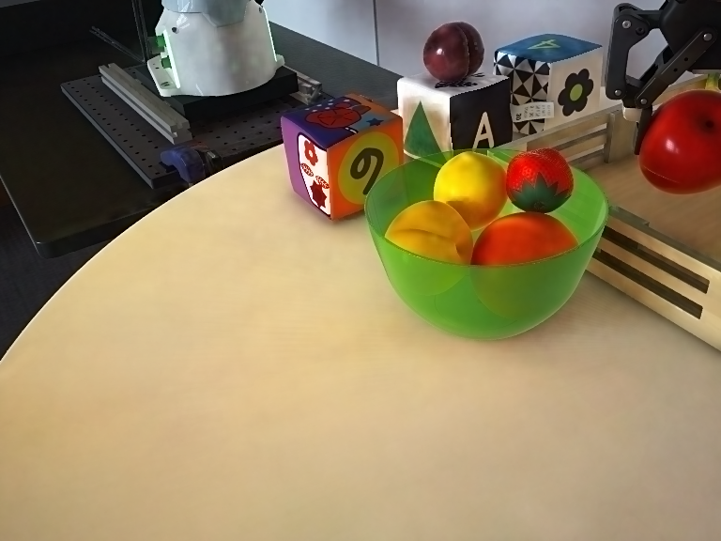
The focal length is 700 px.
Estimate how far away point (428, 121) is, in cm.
64.7
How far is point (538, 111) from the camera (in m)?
0.662
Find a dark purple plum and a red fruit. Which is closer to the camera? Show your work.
Dark purple plum: pixel (465, 55), depth ≈ 61.9 cm
Red fruit: pixel (551, 177), depth ≈ 45.1 cm
Depths: 45.1 < 61.9
Closer to the camera: red fruit
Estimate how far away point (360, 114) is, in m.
0.598
